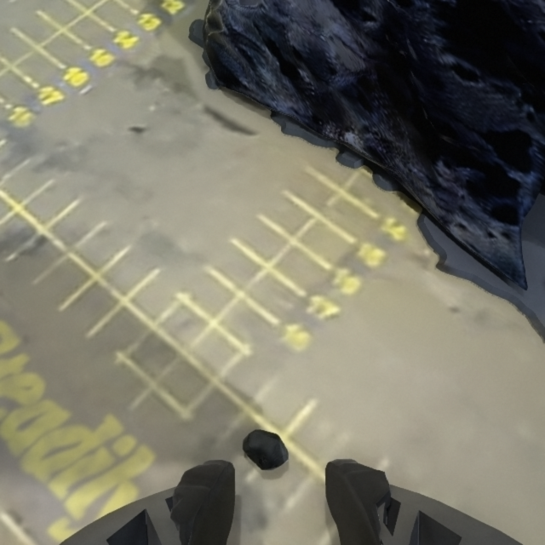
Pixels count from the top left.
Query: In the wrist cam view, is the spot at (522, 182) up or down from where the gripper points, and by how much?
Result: Up: 0.060 m
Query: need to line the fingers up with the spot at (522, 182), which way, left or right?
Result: Right
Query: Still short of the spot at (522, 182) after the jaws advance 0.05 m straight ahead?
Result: Nope
